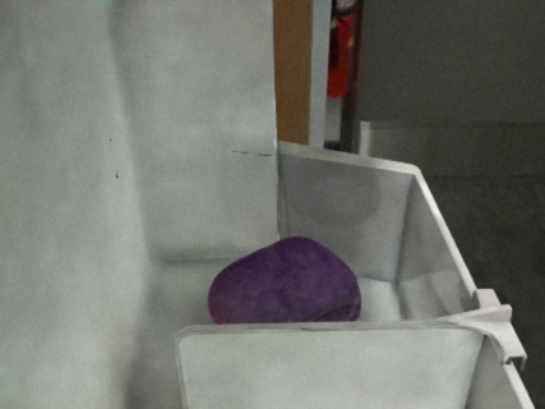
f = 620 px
(1) The surface at (285, 81) or the surface at (474, 293), farther from camera? Reply in plain English.
Solution: Looks like the surface at (285, 81).
(2) Tell me the distance between the camera and the surface at (530, 324). A rough figure will do. Reply in plain English.
Solution: Estimated at 63 in.
(3) i need the depth for the surface at (368, 219)
A rough figure will do. Reply in plain English.
Solution: Looks like 16 in.
(4) Length of the straight line joining the surface at (474, 293) and the surface at (285, 81)? A rough figure will do. Reply in plain English.
Solution: That's roughly 46 in.
(5) Distance from the surface at (530, 324) to the surface at (349, 15)? A rough figure will do. Reply in plain English.
Solution: Roughly 39 in.
(6) Depth estimate for the surface at (349, 15), please. A rough figure will do. Reply in plain English.
Solution: Depth: 71 in.
(7) What's the range from the camera to the surface at (36, 202)? A rough figure will do. Reply in plain English.
Solution: Close to 8 in.
